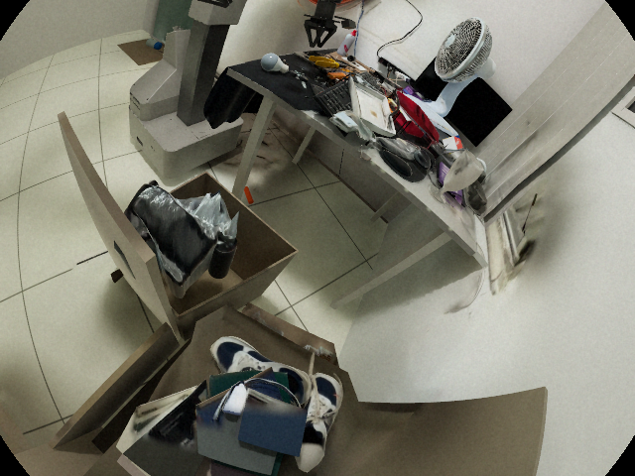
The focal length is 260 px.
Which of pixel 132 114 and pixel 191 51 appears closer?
pixel 191 51

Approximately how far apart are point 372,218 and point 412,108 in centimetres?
101.7

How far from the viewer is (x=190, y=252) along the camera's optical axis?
0.56 metres

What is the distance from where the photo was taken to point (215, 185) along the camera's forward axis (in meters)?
0.78

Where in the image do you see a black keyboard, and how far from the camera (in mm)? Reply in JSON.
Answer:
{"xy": [336, 93], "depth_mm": 595}

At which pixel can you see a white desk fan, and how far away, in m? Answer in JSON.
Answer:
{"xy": [474, 56], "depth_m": 0.611}

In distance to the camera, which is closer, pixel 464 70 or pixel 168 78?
pixel 464 70

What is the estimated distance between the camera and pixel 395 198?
59.52 inches

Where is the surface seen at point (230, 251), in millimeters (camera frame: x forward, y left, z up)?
(624, 219, -34)

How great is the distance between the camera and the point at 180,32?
806 millimetres

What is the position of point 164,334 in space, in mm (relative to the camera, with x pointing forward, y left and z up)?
(524, 376, -238)

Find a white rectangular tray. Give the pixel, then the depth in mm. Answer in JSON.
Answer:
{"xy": [378, 104], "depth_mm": 700}

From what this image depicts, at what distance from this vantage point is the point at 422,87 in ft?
3.40

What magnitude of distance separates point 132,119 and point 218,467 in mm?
1480

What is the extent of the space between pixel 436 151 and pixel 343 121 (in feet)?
1.35

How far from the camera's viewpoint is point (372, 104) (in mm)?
678

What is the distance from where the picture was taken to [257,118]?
0.70 metres

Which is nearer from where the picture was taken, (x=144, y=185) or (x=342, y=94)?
(x=144, y=185)

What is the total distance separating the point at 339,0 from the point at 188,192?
2.482 ft

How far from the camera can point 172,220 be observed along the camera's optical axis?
1.683ft

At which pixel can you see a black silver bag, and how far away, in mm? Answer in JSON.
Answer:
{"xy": [173, 230], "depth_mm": 519}
